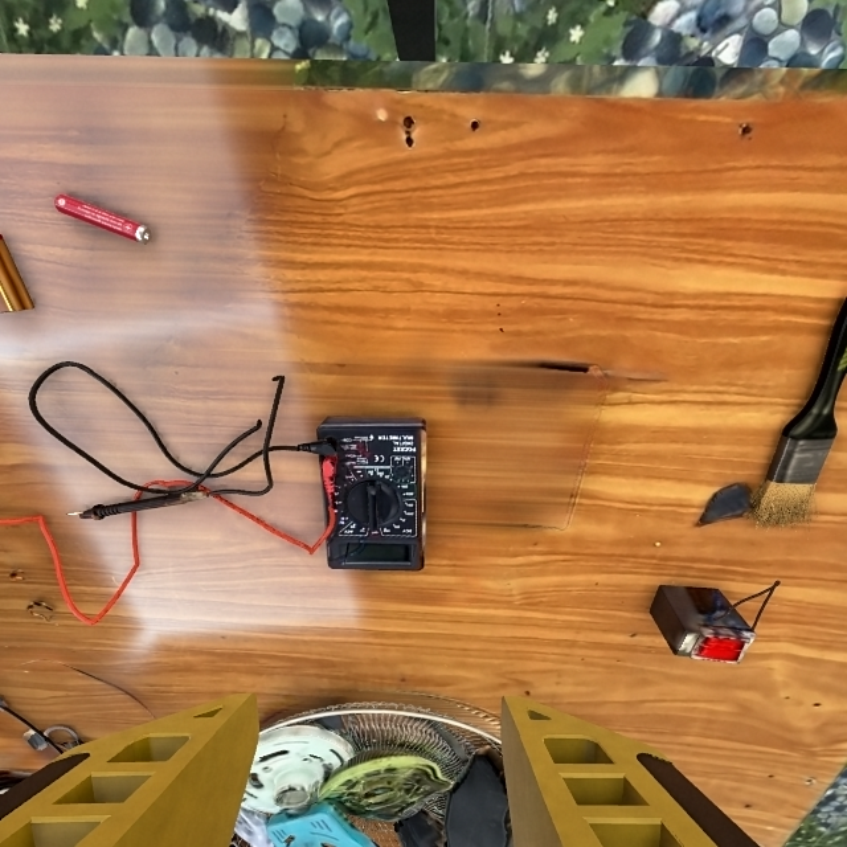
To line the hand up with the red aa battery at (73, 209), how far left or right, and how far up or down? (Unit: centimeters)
Left: 19.2 centimetres and up: 17.9 centimetres.
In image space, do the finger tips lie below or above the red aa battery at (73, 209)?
Below.
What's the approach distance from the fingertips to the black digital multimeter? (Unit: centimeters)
19.0 centimetres.
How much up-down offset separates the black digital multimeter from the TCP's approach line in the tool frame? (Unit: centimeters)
Up: 0.8 centimetres.
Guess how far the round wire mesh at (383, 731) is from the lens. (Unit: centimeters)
44.5 centimetres.
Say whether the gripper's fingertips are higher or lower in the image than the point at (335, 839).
Higher.
